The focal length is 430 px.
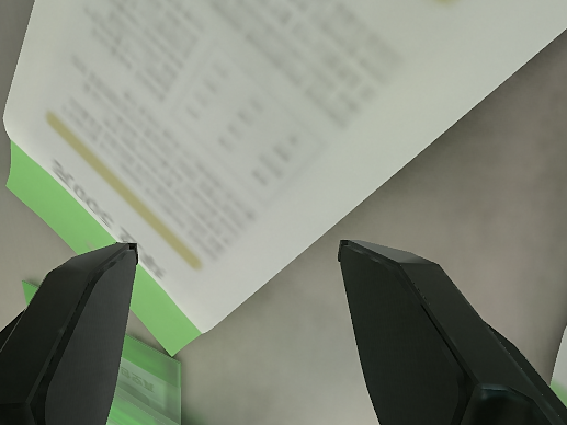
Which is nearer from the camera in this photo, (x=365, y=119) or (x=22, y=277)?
(x=365, y=119)

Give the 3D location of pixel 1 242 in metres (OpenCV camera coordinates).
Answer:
(-0.197, 0.021, 0.277)

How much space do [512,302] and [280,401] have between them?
12.8 centimetres

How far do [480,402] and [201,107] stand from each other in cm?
11.4

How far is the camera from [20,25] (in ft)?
0.63

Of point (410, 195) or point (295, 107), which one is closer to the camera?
point (295, 107)

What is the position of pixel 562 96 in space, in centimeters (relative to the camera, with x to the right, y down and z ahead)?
(7.8, -3.3, 13.2)

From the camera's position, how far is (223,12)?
0.402 feet

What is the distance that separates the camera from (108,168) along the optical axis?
0.17 m

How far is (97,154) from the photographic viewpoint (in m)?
0.17

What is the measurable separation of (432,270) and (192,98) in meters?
0.10

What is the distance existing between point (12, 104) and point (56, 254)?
11.7 centimetres

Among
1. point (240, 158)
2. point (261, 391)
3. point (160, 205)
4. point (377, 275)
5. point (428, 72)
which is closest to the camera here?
point (377, 275)

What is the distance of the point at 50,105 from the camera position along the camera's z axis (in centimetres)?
16.3

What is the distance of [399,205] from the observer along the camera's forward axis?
0.16m

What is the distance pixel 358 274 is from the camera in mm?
91

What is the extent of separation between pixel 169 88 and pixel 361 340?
0.329 feet

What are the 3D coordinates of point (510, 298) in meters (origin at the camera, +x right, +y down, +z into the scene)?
(0.079, 0.030, 0.162)

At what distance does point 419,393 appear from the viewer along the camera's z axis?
64 mm

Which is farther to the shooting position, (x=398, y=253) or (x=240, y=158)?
(x=240, y=158)

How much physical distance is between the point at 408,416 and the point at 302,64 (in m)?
0.09

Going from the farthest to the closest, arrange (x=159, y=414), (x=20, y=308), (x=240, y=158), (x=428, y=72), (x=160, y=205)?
(x=20, y=308) → (x=159, y=414) → (x=160, y=205) → (x=240, y=158) → (x=428, y=72)

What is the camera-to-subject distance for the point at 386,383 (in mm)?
76
